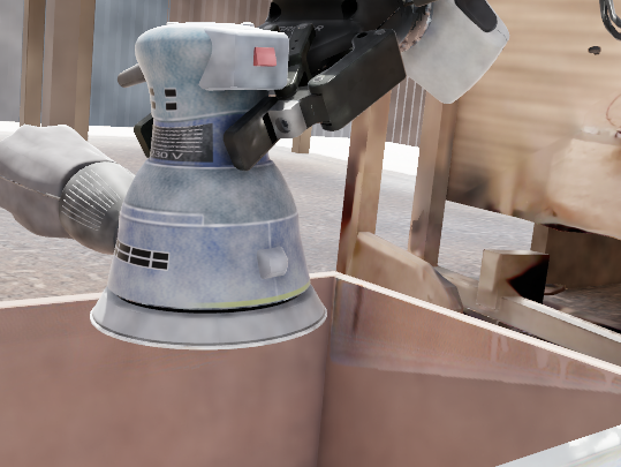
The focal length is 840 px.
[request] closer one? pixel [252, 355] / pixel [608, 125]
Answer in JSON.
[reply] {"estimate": "pixel [252, 355]"}
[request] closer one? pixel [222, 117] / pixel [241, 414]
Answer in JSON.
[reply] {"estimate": "pixel [222, 117]"}
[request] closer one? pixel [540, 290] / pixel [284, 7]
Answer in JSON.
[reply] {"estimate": "pixel [284, 7]"}
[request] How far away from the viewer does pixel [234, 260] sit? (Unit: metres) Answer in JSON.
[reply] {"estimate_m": 0.397}
